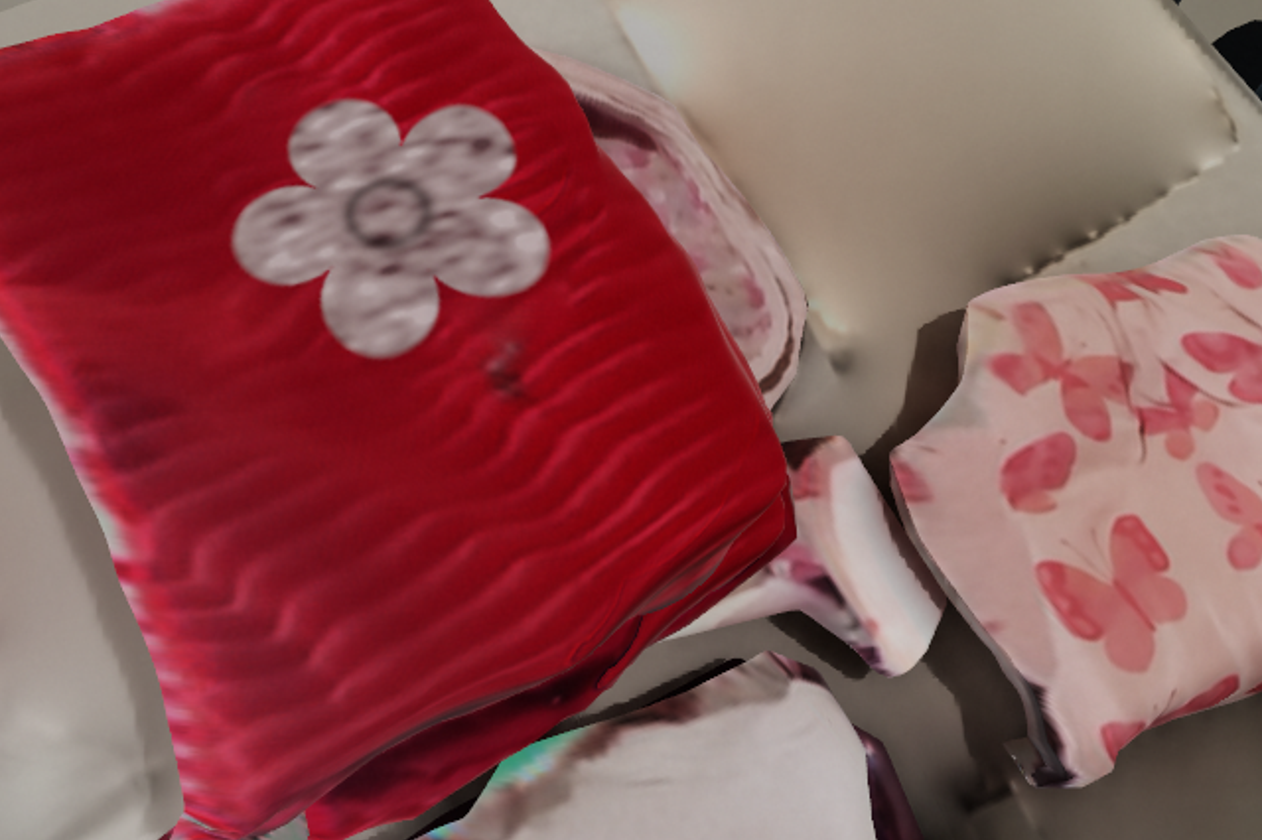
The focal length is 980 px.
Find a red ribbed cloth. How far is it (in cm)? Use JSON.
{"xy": [383, 440], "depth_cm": 27.9}
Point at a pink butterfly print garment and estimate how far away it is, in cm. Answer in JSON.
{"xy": [1079, 491], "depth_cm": 37.3}
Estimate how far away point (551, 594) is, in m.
0.259
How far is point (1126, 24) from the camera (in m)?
0.514
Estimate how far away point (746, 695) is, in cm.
34.1
